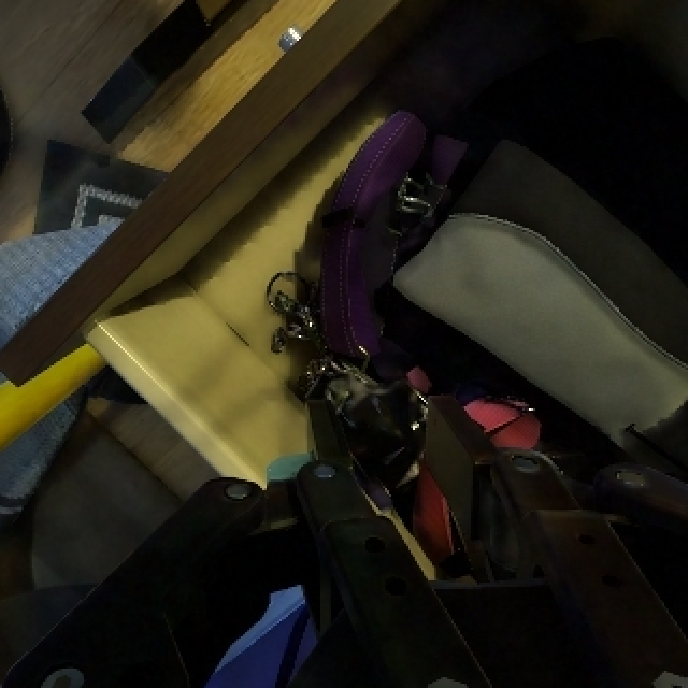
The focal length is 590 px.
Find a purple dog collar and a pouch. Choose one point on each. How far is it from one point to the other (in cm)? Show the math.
Purple dog collar: at (345, 284), depth ≈ 33.8 cm
Pouch: at (588, 256), depth ≈ 31.4 cm
Gap in the image plane ≈ 12.7 cm
Depth gap = 33.8 − 31.4 = 2.4 cm
Distance = √(gap in the image plane² + depth gap²) = √(12.7² + 2.4²) = 12.9 cm
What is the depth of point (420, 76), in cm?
36.2
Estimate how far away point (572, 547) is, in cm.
8.8
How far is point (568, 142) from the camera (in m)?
0.311
